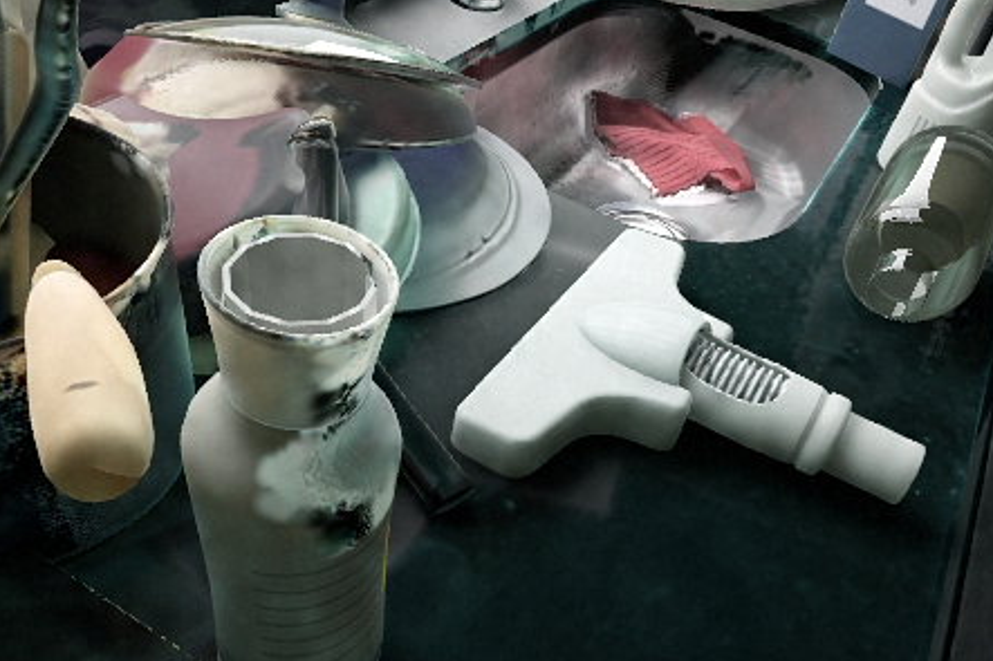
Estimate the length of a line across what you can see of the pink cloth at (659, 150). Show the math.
Actual size ≈ 17.4 cm
Edges: (594, 133), (752, 175)
Size in the image = √((752 - 594)² + (175 - 133)²) = 163 px
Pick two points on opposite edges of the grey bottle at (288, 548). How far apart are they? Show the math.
Actual size ≈ 5.2 cm
Edges: (201, 543), (385, 554)
Size in the image = √((385 - 201)² + (554 - 543)²) = 184 px
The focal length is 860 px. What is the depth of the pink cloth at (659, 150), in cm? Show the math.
Distance from the camera = focal length × actual size / size in the image = 860 × 17.4 / 163 = 91.8 cm
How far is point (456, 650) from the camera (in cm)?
32.6
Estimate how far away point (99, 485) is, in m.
0.11
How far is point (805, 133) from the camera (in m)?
0.91
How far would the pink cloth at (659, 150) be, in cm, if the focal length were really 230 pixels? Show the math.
Distance from the camera = focal length × actual size / size in the image = 230 × 17.4 / 163 = 24.6 cm
